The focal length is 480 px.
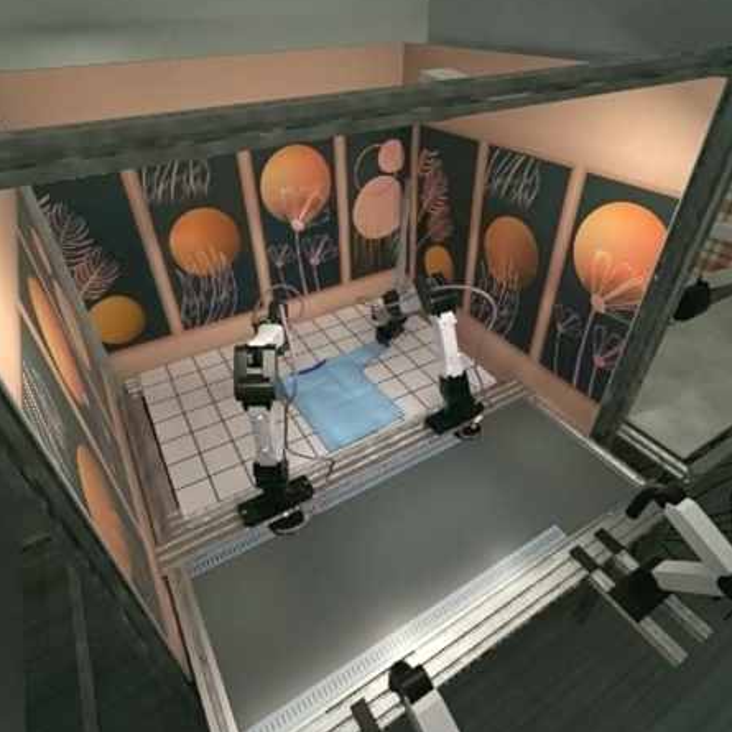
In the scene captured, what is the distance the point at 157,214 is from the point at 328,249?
64.1 centimetres

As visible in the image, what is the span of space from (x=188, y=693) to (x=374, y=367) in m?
1.071

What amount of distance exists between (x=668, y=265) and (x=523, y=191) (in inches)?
17.11

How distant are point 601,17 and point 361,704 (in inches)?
63.34

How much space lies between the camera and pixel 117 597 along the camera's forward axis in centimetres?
79.5

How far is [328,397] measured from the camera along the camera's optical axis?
1.609 metres

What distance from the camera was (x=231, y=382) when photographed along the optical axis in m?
1.685

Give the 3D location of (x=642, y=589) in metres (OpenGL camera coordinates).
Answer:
(0.600, -0.485, -1.044)

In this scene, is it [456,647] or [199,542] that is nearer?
[456,647]

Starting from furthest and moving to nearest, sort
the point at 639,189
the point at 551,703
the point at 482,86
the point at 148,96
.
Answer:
the point at 551,703
the point at 148,96
the point at 639,189
the point at 482,86

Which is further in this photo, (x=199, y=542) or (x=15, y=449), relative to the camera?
(x=199, y=542)

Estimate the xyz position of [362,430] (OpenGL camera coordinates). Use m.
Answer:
(-0.010, -0.199, -1.488)

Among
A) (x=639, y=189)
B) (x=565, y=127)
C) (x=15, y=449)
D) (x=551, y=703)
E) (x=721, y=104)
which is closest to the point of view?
(x=15, y=449)

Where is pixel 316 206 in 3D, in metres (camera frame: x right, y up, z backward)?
(-0.183, 0.594, -1.751)

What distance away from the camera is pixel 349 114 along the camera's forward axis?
55.8cm

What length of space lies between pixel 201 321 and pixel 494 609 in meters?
1.333

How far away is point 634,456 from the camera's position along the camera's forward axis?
93.29 inches

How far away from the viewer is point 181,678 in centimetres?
101.0

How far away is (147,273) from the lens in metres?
1.565

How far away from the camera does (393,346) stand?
1.839m

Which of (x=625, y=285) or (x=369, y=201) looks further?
(x=369, y=201)

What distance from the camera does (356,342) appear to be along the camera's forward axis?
6.101 feet

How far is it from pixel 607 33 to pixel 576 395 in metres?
0.955
